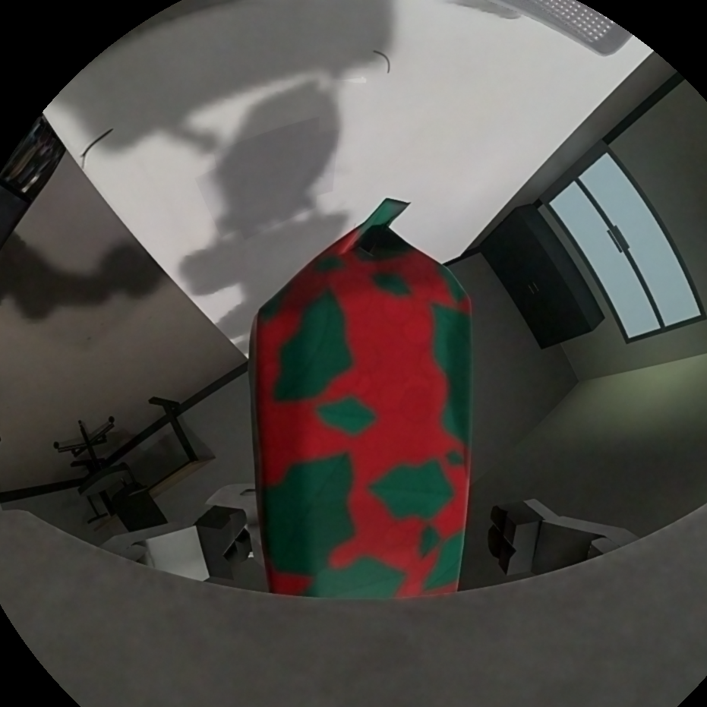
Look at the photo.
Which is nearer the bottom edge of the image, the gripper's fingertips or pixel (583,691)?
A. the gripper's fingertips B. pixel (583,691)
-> B
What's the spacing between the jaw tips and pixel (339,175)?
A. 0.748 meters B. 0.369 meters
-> B
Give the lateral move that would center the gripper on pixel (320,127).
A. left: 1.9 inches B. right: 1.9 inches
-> A
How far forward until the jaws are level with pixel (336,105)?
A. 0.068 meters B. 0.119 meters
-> B
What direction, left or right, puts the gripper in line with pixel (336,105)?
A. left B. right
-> A
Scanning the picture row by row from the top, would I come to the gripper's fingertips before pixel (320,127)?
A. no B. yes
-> A
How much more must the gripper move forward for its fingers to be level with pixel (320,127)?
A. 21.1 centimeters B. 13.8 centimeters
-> B
